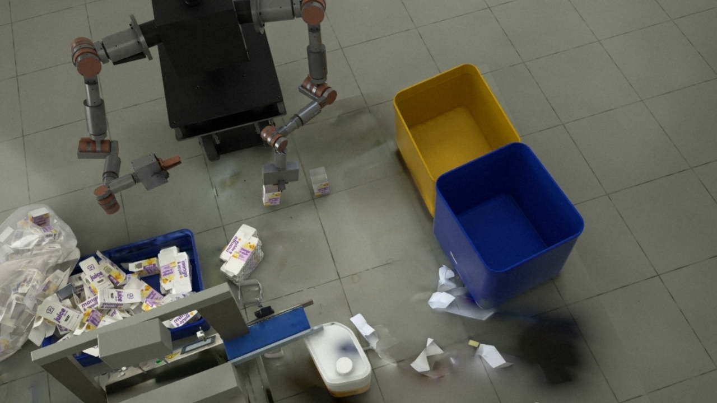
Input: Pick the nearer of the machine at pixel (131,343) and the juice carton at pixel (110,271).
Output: machine
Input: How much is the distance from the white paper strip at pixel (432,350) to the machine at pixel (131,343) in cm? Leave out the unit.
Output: 113
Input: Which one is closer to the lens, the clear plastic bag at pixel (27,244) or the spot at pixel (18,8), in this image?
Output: clear plastic bag at pixel (27,244)
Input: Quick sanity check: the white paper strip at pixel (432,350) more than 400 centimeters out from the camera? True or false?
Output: False
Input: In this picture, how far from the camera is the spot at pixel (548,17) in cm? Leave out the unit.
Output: 339
